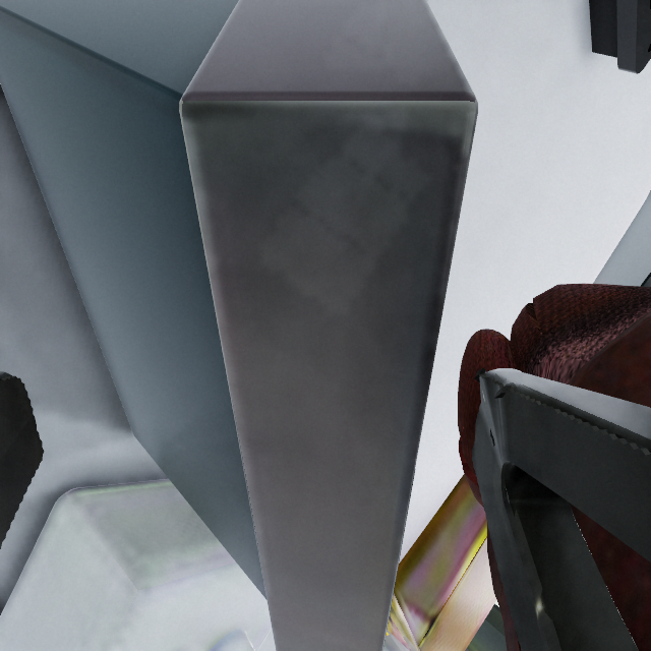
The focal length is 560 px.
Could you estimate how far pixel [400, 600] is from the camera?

about 59.1 cm

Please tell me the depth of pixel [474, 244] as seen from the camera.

about 33.5 cm

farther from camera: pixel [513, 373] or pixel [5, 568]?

pixel [5, 568]

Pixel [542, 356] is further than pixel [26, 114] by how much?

about 7.7 cm

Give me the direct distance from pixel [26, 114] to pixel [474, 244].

about 26.6 cm

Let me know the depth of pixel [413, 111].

about 5.2 cm

